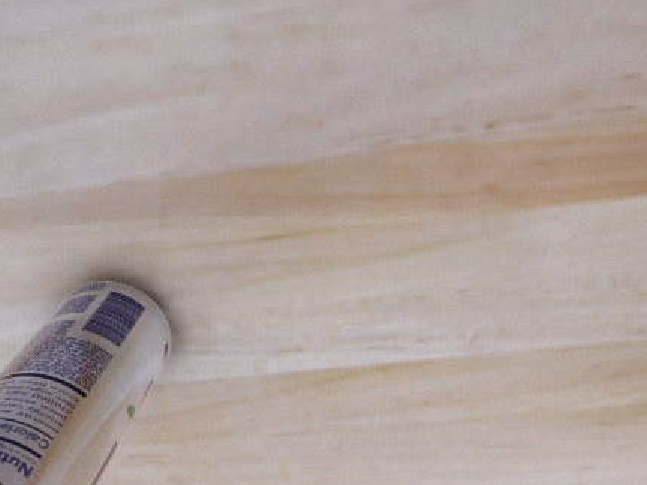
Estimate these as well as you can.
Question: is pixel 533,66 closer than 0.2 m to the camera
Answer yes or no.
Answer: no

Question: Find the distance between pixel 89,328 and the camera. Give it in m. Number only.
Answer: 0.323

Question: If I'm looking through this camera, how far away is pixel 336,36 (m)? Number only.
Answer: 0.304

